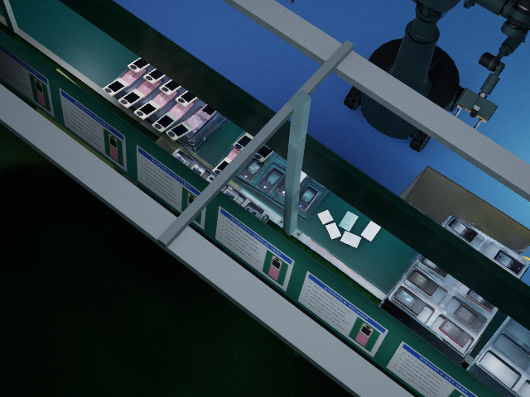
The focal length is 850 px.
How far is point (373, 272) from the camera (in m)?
3.231
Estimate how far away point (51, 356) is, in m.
3.041
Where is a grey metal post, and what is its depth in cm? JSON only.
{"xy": [291, 201], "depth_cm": 304.5}
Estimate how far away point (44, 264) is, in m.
3.199
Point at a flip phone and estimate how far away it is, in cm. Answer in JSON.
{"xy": [167, 121], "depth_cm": 338.3}
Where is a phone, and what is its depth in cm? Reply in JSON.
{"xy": [415, 303], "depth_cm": 300.5}
